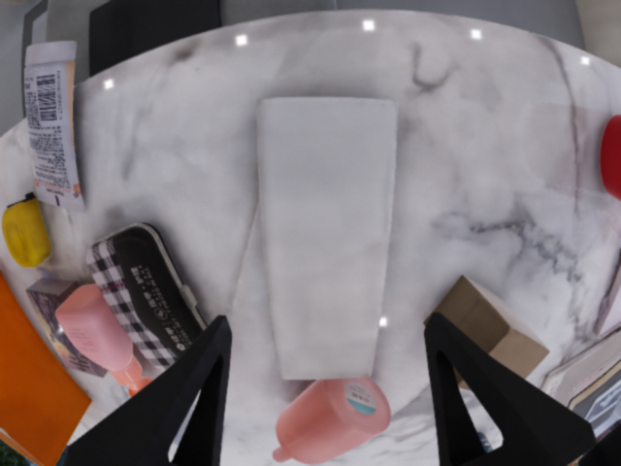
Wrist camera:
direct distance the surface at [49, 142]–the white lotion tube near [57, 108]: 21 mm
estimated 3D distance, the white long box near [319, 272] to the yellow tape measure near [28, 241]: 202 mm
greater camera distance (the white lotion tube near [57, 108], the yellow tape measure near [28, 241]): The yellow tape measure
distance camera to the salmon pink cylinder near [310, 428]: 145 mm
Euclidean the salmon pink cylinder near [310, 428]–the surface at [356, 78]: 197 mm
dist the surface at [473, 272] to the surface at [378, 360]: 88 mm
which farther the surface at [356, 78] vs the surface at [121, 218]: The surface at [121, 218]
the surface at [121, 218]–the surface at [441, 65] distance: 196 mm
